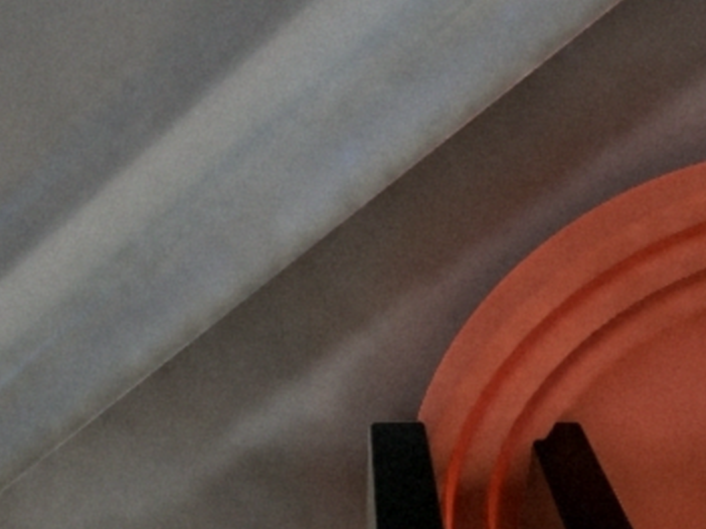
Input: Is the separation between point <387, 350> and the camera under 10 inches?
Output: Yep
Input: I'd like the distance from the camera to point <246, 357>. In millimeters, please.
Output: ~110 millimeters
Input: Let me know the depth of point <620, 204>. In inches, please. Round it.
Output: ~3 inches
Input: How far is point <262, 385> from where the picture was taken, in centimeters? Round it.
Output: ~11 centimeters
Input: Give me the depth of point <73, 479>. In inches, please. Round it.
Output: ~5 inches
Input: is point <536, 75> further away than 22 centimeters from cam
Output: Nope
